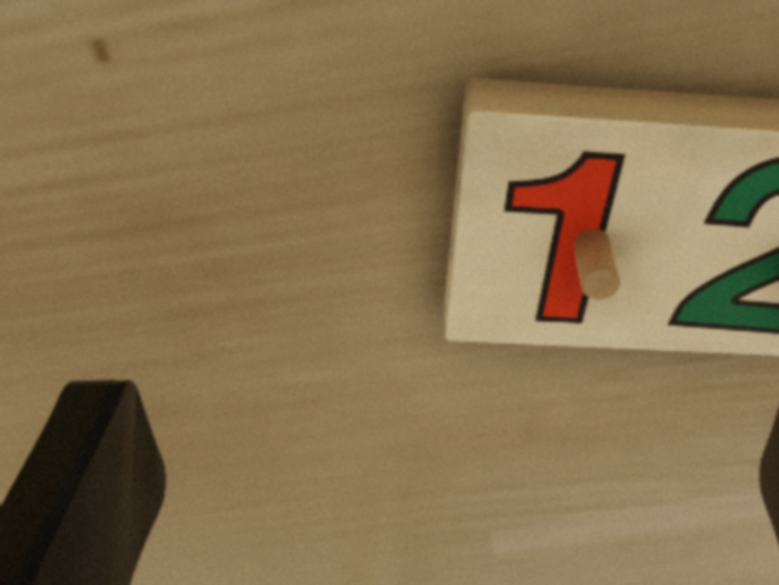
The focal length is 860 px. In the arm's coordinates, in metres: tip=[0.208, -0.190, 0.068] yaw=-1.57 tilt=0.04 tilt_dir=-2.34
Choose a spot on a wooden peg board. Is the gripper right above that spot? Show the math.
Wooden peg board: at (538, 172)
Spot straight below the gripper: (456, 142)
Gap right in the picture: about 0.014 m
Gap up in the picture: about 0.002 m
Picture right, in the arm's axes = (cos(yaw), sin(yaw)) = (cos(-1.57), sin(-1.57)) = (0.001, -1.000)
Picture up, in the arm's axes = (-sin(yaw), cos(yaw)) = (1.000, 0.001)
Move = gap right * picture right + gap up * picture up = 0.014 * (0.001, -1.000) + 0.002 * (1.000, 0.001) = (0.002, -0.014) m
New position = tip + move = (0.208, -0.190) + (0.002, -0.014) = (0.210, -0.204) m
Length of the move = sqrt(0.002^2 + (-0.014)^2) = 0.014 m
Lined up (within 0.02 m)? 0.014 < 0.02, so yes
